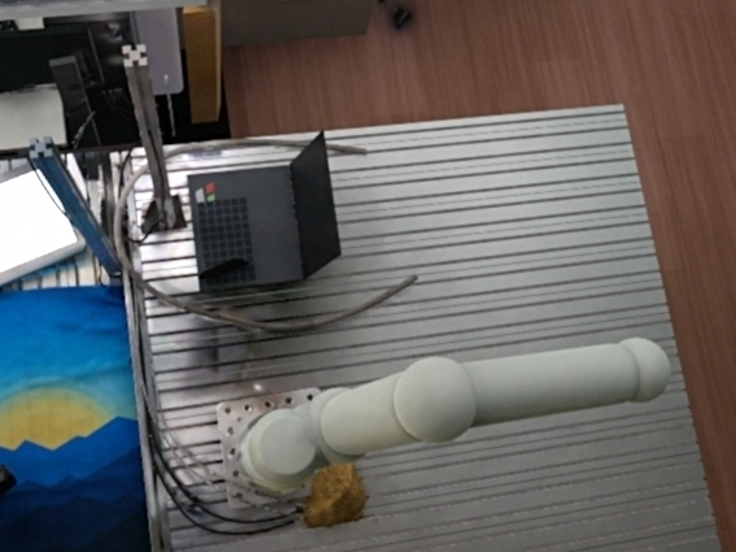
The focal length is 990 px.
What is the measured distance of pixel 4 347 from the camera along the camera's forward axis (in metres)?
2.146

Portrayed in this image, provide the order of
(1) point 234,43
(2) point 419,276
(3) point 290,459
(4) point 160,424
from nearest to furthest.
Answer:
1. (3) point 290,459
2. (4) point 160,424
3. (2) point 419,276
4. (1) point 234,43

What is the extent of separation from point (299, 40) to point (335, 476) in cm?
162.4

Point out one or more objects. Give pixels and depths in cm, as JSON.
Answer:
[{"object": "laptop", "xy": [261, 251], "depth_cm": 217.5}, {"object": "thick grey cable", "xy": [152, 290], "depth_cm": 212.4}, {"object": "white teach pendant tablet", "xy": [4, 220], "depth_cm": 215.3}]

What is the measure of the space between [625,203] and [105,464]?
1.307 meters

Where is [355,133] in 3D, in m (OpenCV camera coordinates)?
(-0.030, -0.330, 2.279)

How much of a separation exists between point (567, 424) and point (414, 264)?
1.604 feet

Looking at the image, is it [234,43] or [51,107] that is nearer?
[51,107]

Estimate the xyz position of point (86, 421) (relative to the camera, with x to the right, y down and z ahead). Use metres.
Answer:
(-0.595, 0.306, 2.139)

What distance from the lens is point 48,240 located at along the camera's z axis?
215.9 cm

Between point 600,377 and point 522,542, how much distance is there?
0.755 m

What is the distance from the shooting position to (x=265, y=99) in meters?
3.135

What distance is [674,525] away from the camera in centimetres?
219.4

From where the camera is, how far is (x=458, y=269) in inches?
88.43

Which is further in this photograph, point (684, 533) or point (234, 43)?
point (234, 43)

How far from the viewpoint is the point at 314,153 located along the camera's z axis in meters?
2.073

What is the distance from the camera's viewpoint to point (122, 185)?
219.2 centimetres

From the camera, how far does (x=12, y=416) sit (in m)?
2.121
